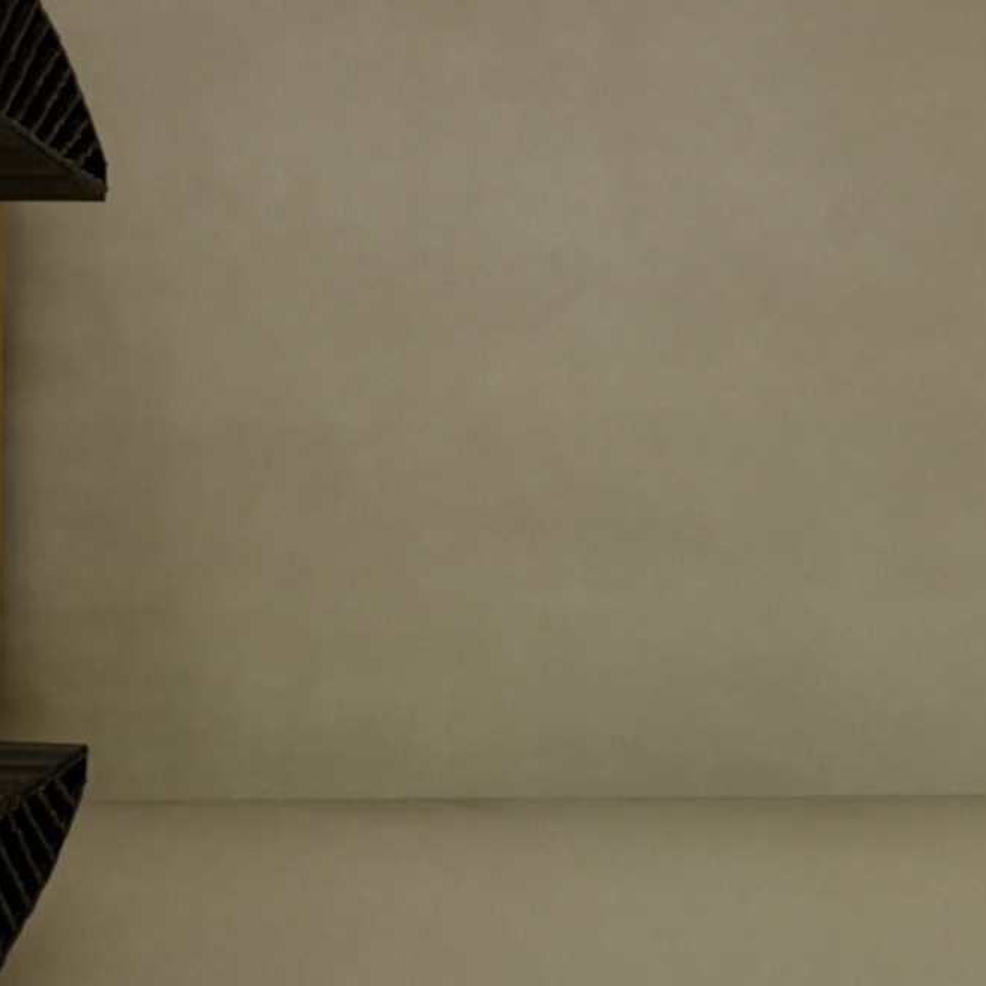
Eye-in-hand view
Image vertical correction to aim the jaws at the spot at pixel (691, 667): Down.
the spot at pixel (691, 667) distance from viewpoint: 272 millimeters.
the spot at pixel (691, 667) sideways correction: 113 millimeters right.
